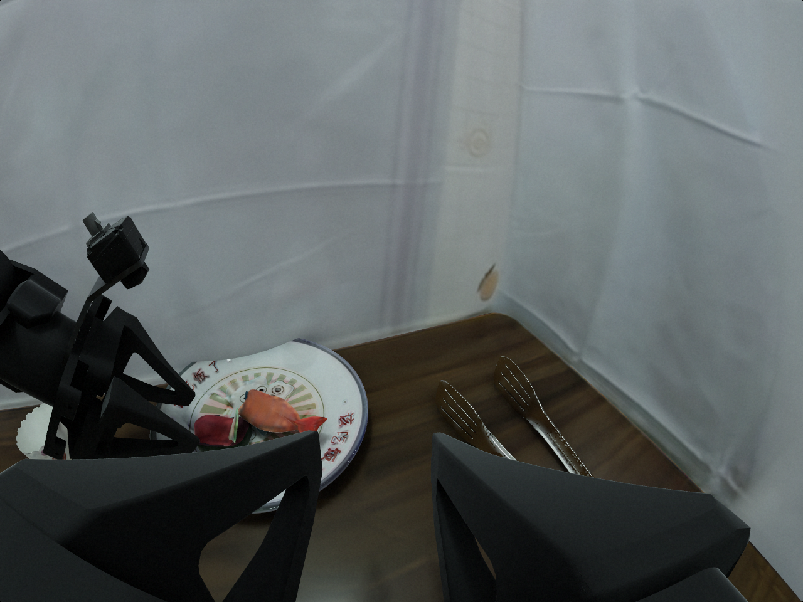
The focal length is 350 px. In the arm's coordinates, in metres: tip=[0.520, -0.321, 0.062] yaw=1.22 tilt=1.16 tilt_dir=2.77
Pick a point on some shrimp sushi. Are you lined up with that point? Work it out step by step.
Shrimp sushi: pixel (276, 411)
Spot straight below the gripper: (380, 576)
Error right in the picture ≈ -0.083 m
Error up in the picture ≈ 0.107 m
Picture right, in the arm's axes = (cos(yaw), sin(yaw)) = (cos(1.22), sin(1.22)) = (0.344, 0.939)
Picture up, in the arm's axes = (-sin(yaw), cos(yaw)) = (-0.939, 0.344)
Move = error right × picture right + error up × picture up = -0.083 × (0.344, 0.939) + 0.107 × (-0.939, 0.344) = (-0.129, -0.041) m
Goal = tip + move = (0.520, -0.321) + (-0.129, -0.041) = (0.391, -0.362) m
Length of the move = √((-0.129)² + (-0.041)²) = 0.135 m
Lined up (within 0.02 m)? 0.135 ≥ 0.02, so no
